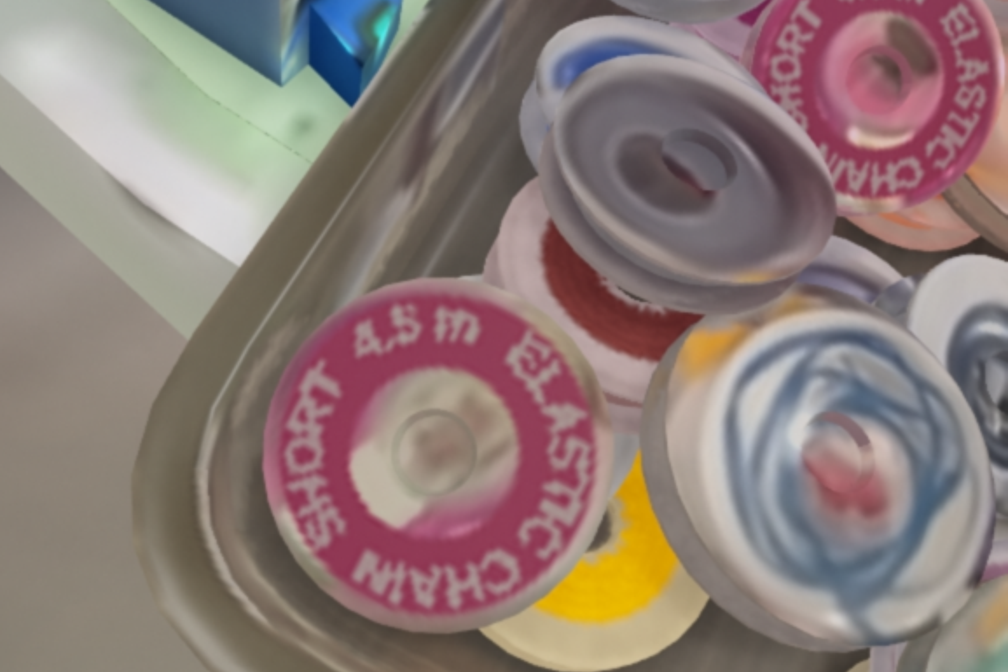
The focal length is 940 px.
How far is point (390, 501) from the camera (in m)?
0.15
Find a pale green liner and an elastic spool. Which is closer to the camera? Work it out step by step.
Pale green liner: pixel (275, 114), depth ≈ 20.6 cm
Elastic spool: pixel (759, 489), depth ≈ 14.7 cm
Compare the depths: 14.7 < 20.6
Answer: elastic spool
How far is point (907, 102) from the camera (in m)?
0.19
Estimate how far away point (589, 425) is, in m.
0.15
